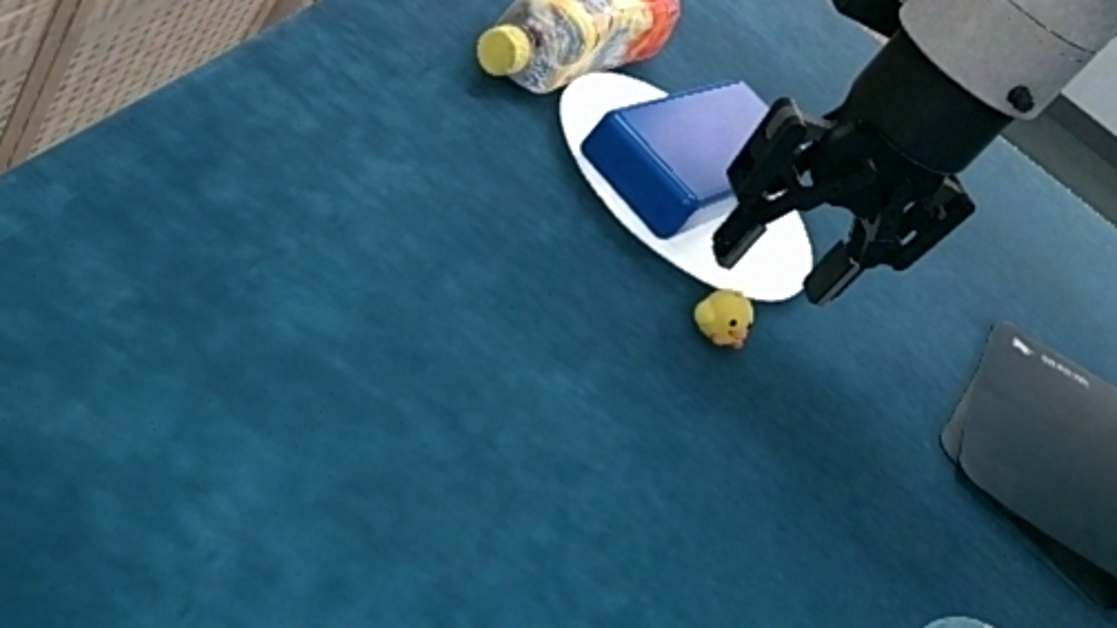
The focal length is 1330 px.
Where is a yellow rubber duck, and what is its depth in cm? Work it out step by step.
Location: (713, 318)
Edge pixels: (695, 309), (752, 322)
Apparent span = sqrt((752 - 695)**2 + (322 - 309)**2) = 58 px
Physical span ~ 3.4 cm
Distance = focal length * physical span / apparent span = 1330 * 3.4 / 58 = 78.0 cm
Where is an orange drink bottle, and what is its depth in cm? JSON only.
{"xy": [600, 32], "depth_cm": 88.8}
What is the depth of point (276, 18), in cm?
174.7
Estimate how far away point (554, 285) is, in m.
0.754
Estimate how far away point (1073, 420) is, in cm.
93.2
